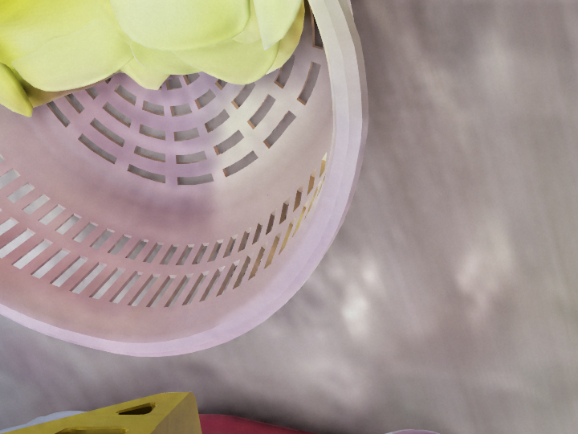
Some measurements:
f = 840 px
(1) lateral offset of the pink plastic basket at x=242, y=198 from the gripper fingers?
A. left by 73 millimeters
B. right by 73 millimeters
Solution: A. left by 73 millimeters
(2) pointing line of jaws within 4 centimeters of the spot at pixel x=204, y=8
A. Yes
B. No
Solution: B. No
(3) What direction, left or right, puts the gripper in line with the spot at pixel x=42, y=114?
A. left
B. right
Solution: A. left
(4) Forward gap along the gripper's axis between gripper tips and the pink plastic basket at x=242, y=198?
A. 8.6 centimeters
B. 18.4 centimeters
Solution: B. 18.4 centimeters
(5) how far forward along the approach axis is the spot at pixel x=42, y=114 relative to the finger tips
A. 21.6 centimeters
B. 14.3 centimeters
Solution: A. 21.6 centimeters
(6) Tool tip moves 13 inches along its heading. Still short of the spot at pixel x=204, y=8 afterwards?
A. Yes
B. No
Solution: B. No
